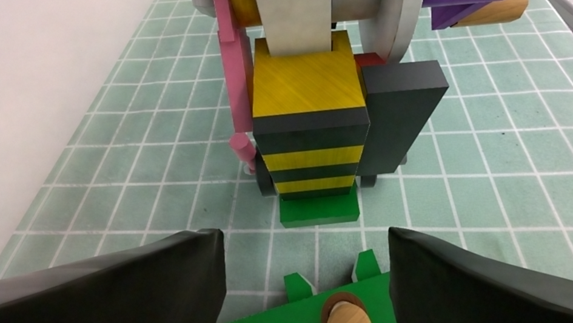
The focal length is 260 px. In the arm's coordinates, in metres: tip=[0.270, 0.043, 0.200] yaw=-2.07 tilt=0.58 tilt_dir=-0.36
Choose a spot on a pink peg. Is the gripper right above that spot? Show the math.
Pink peg: pixel (238, 146)
Going straight down, the gripper lands at: (324, 282)
Error right in the image ≈ -0.056 m
Error up in the image ≈ 0.082 m
Image right, in the arm's axes = (cos(yaw), sin(yaw)) = (cos(-2.07), sin(-2.07)) = (-0.479, -0.878)
Image up, in the arm's axes = (-sin(yaw), cos(yaw)) = (0.878, -0.479)
Move = error right · image right + error up · image up = -0.056 · (-0.479, -0.878) + 0.082 · (0.878, -0.479) = (0.099, 0.010) m
Target = tip + move = (0.270, 0.043) + (0.099, 0.010) = (0.369, 0.053) m
Length of the move = √(0.099² + 0.010²) = 0.100 m
Lined up (within 0.02 m)? 0.100 ≥ 0.02, so no
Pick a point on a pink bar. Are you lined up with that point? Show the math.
Pink bar: pixel (232, 59)
Going straight down, the gripper lands at: (324, 282)
Error right in the image ≈ -0.022 m
Error up in the image ≈ 0.057 m
Image right, in the arm's axes = (cos(yaw), sin(yaw)) = (cos(-2.07), sin(-2.07)) = (-0.479, -0.878)
Image up, in the arm's axes = (-sin(yaw), cos(yaw)) = (0.878, -0.479)
Move = error right · image right + error up · image up = -0.022 · (-0.479, -0.878) + 0.057 · (0.878, -0.479) = (0.061, -0.008) m
Target = tip + move = (0.270, 0.043) + (0.061, -0.008) = (0.331, 0.035) m
Length of the move = √(0.061² + (-0.008)²) = 0.062 m
Lined up (within 0.02 m)? 0.062 ≥ 0.02, so no
